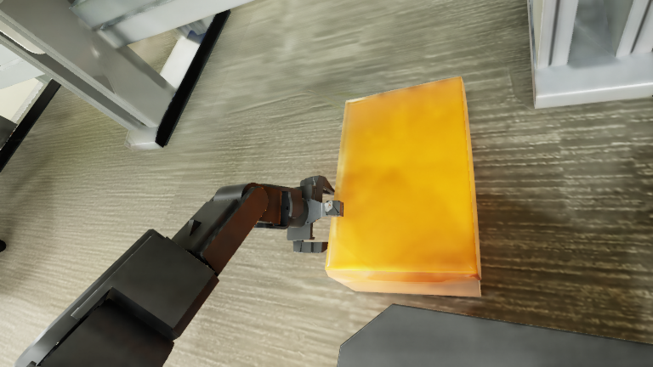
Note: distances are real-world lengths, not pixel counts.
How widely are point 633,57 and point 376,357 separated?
735mm

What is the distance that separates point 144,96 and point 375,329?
1.22m

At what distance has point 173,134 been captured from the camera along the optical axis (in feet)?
4.41

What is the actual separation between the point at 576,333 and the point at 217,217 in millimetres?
428

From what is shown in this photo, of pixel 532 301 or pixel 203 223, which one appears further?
pixel 532 301

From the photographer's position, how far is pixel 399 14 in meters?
1.09

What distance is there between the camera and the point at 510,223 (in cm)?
65.5

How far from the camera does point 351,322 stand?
0.70 meters

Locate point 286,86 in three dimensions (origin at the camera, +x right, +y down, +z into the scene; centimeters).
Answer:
(-14.1, -34.1, 117.5)

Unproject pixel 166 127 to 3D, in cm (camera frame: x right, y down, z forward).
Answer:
(-63.2, -22.0, 132.4)

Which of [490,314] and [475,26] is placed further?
[475,26]

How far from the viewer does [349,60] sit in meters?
1.09

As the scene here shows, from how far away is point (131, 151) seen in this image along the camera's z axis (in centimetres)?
142.5

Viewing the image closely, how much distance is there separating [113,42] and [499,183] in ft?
4.19

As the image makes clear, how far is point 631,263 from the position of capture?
1.797ft

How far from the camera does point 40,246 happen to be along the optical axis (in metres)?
1.38

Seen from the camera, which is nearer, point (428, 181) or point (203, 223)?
point (203, 223)
